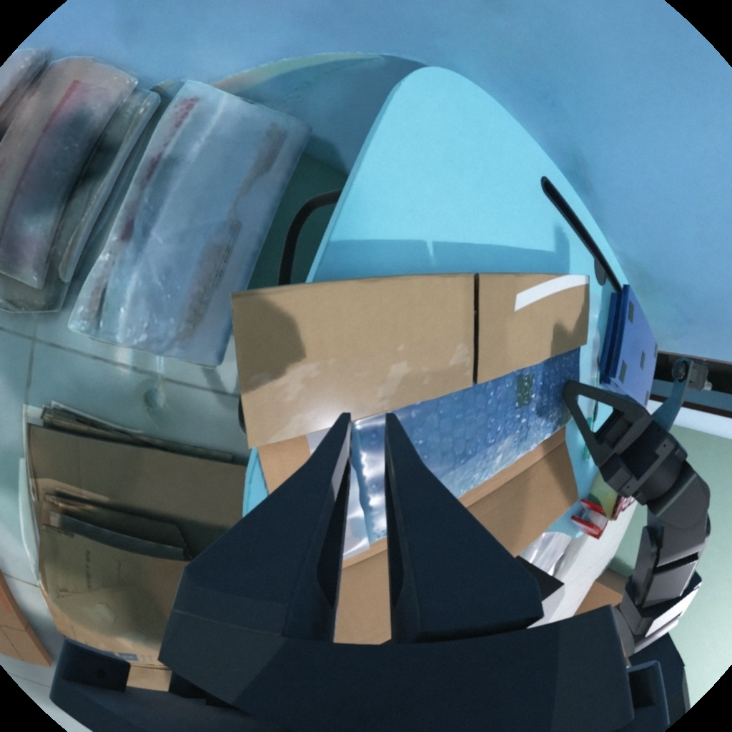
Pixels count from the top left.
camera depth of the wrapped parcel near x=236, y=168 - 9.6 in.
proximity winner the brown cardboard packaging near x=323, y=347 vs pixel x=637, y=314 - The brown cardboard packaging near x=323, y=347.
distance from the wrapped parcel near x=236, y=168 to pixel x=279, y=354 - 9.0 in.
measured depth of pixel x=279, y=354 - 4.9 in.
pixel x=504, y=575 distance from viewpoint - 1.6 in.
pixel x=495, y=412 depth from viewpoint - 8.1 in.
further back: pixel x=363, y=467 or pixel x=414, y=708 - Pixel x=363, y=467.
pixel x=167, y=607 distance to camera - 11.1 in.
